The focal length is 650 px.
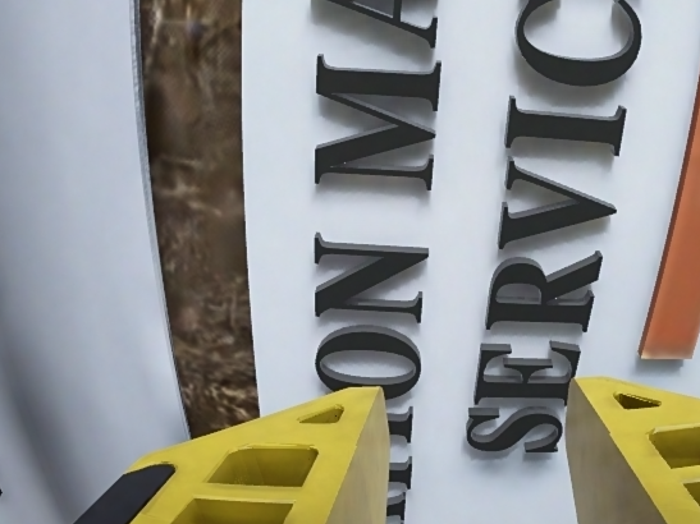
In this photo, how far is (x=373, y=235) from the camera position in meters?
0.133

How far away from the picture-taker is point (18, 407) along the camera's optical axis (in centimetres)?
22.2

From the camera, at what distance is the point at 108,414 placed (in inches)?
8.56

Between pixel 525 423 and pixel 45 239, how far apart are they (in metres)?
0.147

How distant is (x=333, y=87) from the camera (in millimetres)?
117

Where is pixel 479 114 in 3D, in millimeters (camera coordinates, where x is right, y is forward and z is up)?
(24, 119, 28)

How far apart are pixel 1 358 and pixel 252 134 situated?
0.491ft

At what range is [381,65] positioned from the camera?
0.116 meters

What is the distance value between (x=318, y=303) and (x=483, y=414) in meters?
0.048

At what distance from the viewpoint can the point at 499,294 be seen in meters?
0.137

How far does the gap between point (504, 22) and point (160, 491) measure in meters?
0.095

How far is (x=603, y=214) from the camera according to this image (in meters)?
0.123

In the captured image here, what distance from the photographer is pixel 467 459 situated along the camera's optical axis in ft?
0.525

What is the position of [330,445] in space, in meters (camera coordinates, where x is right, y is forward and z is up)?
(-0.003, 0.075, -0.021)

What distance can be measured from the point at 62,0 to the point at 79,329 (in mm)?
102

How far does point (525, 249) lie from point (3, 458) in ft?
0.742

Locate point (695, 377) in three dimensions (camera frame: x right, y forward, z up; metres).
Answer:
(0.084, 0.144, -0.030)

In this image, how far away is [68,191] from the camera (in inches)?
7.01
